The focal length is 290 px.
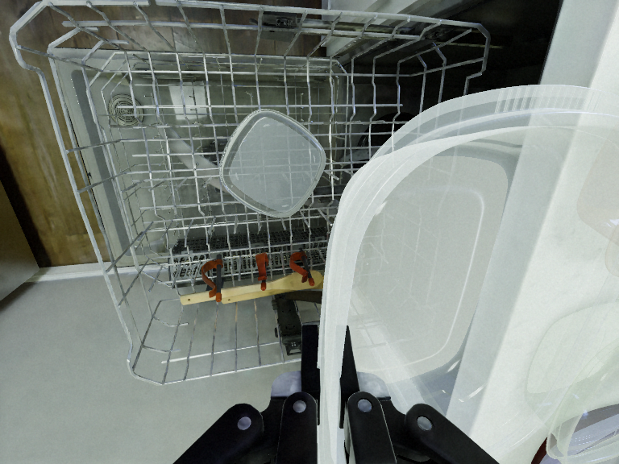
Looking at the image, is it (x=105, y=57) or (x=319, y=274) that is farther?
(x=105, y=57)

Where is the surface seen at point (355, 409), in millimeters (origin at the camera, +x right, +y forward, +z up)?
(16, 97, -60)

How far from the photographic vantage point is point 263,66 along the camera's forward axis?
2.495 feet

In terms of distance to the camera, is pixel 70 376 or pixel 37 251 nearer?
pixel 70 376

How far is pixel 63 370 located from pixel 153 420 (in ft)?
0.909

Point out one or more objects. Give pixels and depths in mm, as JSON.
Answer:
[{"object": "dishwasher rack", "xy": [284, 25], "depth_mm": 351}, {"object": "clear container", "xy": [274, 187], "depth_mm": 451}, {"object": "black utensil", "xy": [292, 295], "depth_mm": 637}, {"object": "wooden spatula", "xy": [234, 298], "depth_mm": 628}]

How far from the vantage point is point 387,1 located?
0.499 metres

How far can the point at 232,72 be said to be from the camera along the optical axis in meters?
0.474

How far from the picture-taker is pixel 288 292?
2.149ft

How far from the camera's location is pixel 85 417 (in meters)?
0.530

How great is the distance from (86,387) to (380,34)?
2.718 ft

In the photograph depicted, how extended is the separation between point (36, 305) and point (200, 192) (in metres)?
0.573

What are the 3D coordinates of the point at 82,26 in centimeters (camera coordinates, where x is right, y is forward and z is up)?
(-24.7, 31.0, 22.4)

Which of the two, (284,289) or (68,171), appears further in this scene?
(284,289)

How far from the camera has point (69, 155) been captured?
91.5 centimetres

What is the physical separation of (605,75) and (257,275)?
0.709 m

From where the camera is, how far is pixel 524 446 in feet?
1.211

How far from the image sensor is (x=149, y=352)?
67.5cm
